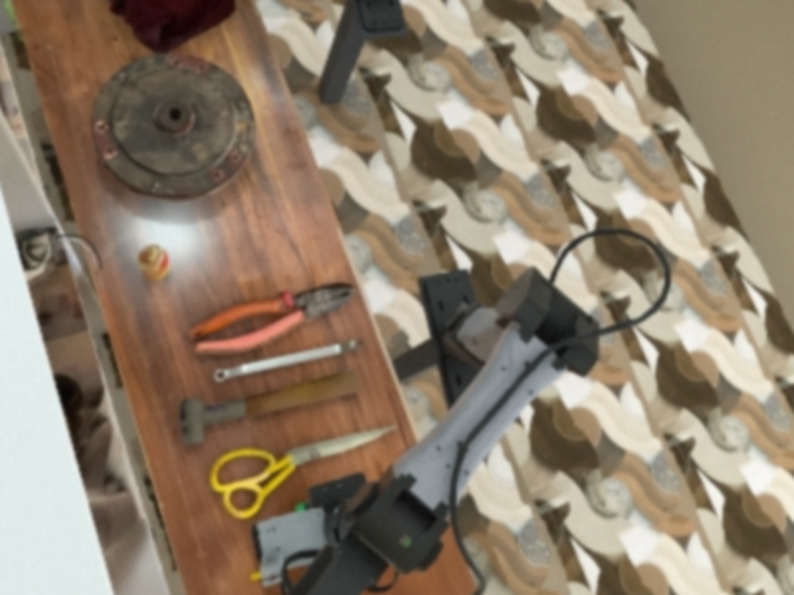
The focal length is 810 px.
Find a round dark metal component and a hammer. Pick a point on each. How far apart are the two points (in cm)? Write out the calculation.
Round dark metal component: pixel (212, 139), depth ≈ 111.0 cm
Hammer: pixel (290, 393), depth ≈ 108.5 cm
Gap across the image ≈ 35.9 cm
Depth gap = 111.0 - 108.5 = 2.5 cm
Straight-line distance = sqrt(gap across the image^2 + depth gap^2) = sqrt(35.9^2 + 2.5^2) = 36.0 cm
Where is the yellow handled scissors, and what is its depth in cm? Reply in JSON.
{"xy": [251, 484], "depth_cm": 105.1}
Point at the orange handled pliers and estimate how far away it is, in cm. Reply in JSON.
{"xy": [324, 295], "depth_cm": 115.5}
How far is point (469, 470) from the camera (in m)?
0.739
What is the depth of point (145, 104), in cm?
109.7
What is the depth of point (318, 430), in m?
1.106
